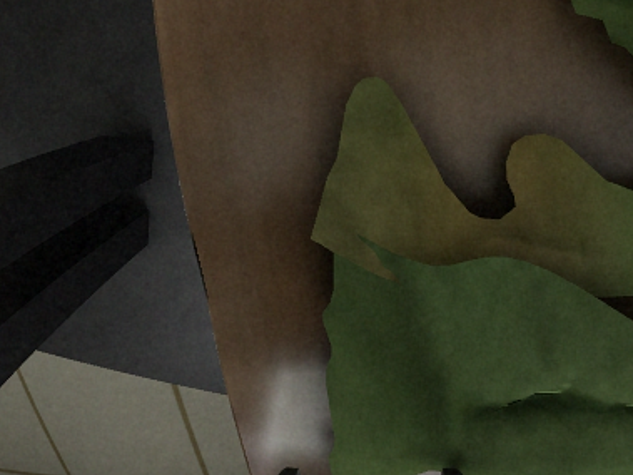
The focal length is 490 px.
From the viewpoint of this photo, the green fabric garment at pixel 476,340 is 7.6cm away.
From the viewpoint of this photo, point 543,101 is 8.5cm away.
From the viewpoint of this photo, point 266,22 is 8.6cm away.
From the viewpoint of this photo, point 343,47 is 8.6cm away.
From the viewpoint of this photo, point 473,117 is 8.8cm away.
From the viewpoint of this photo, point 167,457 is 111.3cm away.
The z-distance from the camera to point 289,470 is 8.9cm.
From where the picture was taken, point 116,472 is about 115.3cm away.
